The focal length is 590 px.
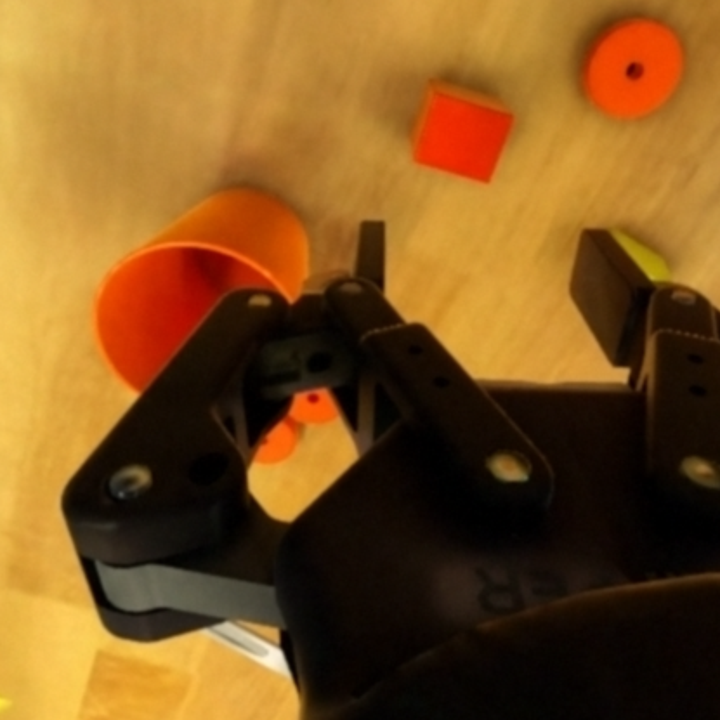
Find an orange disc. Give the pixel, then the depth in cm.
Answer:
[632, 99], 22.6 cm

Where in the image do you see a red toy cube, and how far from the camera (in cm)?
(467,136), 21.6 cm

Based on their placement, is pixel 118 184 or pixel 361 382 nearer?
pixel 361 382

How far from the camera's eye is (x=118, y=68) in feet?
0.785

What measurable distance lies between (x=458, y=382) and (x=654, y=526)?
1.26 inches

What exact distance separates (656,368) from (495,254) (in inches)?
7.60

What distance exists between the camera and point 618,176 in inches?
10.02

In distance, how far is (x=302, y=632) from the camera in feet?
0.231

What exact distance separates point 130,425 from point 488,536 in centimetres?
5.2

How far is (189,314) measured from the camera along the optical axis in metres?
0.270

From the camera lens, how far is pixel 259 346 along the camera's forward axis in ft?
0.363

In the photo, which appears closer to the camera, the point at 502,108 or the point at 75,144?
the point at 502,108

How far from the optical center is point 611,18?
21.7 cm

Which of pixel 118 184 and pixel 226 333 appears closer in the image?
pixel 226 333

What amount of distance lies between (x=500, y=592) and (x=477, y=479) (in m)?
0.013

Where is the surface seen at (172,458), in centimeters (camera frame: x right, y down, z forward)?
(-2.5, 1.3, 8.4)

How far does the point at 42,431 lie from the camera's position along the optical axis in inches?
14.24

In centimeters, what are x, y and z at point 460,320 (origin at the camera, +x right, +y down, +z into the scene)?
(5.3, -2.3, 30.3)

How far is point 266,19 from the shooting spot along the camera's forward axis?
0.225m
